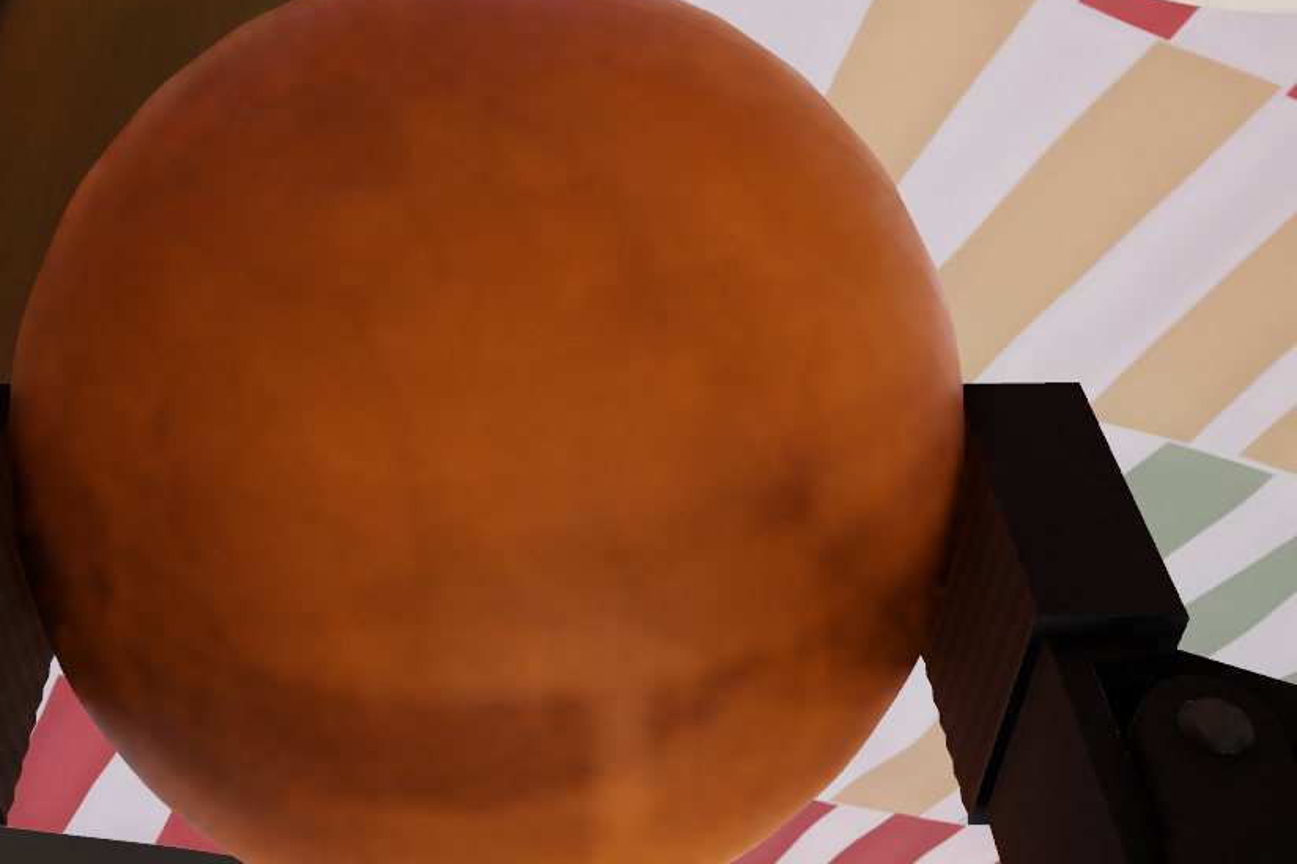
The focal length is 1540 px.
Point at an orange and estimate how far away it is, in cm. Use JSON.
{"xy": [562, 461], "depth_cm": 7.3}
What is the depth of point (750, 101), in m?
0.084
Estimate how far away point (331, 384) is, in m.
0.074
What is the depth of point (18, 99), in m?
0.261
